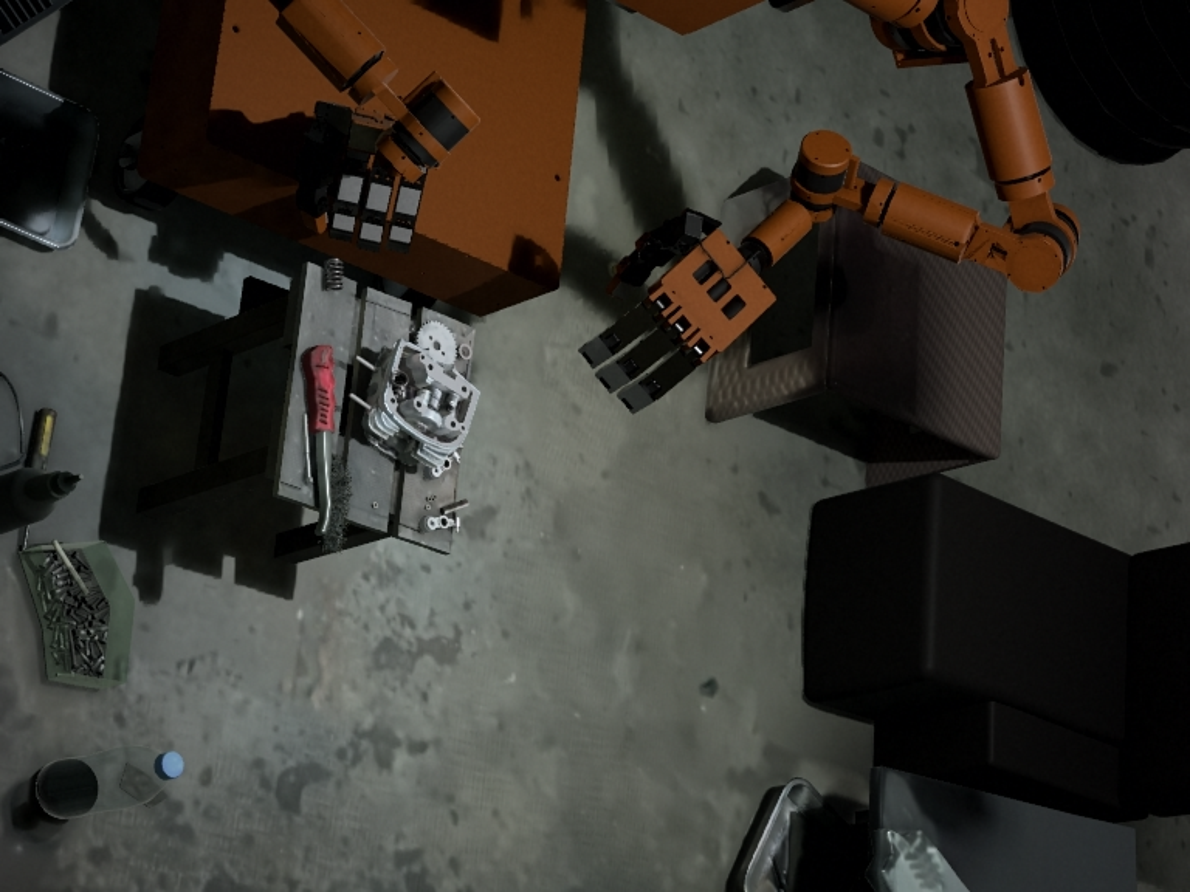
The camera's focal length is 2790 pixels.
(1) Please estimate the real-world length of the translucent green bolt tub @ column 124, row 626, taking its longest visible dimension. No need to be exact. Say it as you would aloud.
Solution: Nineteen centimetres
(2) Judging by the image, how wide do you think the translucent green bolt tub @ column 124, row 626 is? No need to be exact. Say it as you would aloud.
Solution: Twelve centimetres
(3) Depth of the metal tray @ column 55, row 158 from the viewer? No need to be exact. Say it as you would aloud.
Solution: Three hundred sixty-two centimetres
